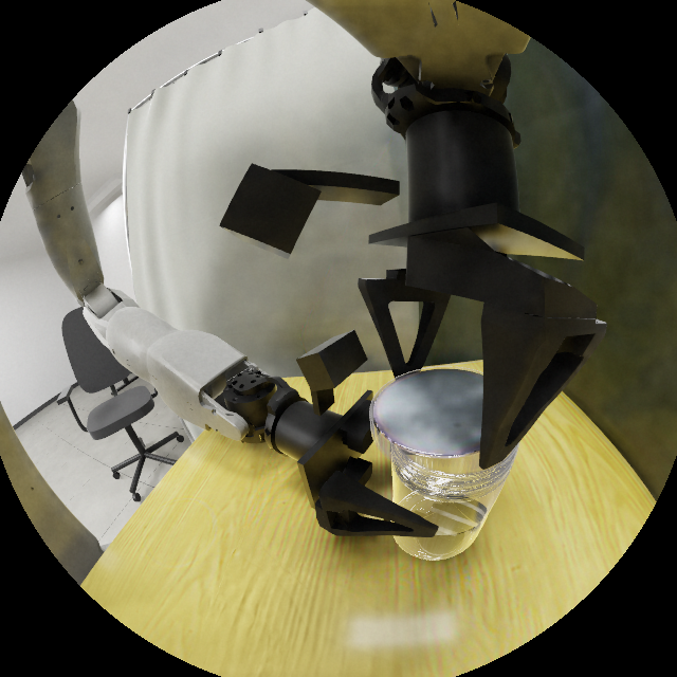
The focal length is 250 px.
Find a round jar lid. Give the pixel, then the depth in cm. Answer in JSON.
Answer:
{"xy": [421, 432], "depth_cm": 11.1}

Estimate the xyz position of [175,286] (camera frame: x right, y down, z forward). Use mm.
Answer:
(-457, -146, 575)

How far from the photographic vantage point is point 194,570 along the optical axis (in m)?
0.127

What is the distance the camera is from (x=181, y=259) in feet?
1.807

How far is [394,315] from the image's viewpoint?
0.441 meters

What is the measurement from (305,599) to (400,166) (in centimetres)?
56.0

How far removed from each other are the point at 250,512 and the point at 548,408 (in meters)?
0.408

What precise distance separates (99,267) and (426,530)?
63.8 centimetres

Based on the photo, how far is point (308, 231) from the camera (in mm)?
451

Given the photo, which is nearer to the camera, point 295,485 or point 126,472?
point 295,485

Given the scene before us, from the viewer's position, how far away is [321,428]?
0.191 m

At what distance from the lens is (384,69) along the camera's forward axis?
0.072m

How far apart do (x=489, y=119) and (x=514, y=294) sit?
8.6cm

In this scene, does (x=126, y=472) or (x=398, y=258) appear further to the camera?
(x=126, y=472)

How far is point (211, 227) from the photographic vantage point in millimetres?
511

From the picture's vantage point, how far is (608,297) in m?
0.163

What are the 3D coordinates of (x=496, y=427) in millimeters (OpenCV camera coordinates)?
(55, 31, 70)
